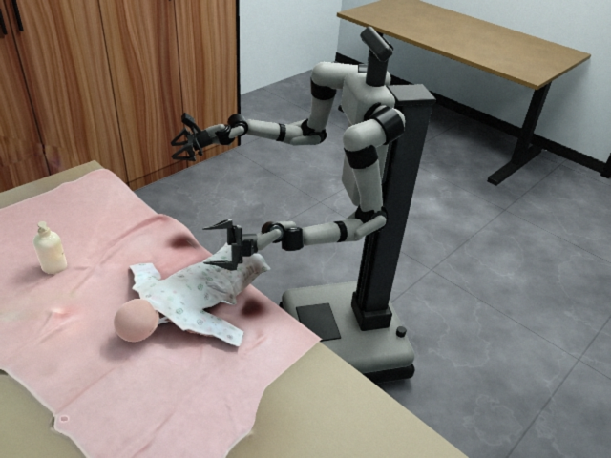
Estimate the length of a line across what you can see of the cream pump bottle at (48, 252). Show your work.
Physical size: about 7.4 cm
Endpoints: (37, 256), (62, 249)
Size in the image = sqrt((62 - 37)^2 + (256 - 249)^2) = 26 px
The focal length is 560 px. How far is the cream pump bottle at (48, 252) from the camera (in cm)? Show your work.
Depth = focal length * physical size / size in the image = 560 * 7.4 / 26 = 159.4 cm
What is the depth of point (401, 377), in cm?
229.8
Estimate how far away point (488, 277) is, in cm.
292.2
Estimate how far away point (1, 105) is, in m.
2.52
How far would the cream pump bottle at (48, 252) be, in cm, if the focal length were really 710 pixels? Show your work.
Depth = focal length * physical size / size in the image = 710 * 7.4 / 26 = 202.1 cm
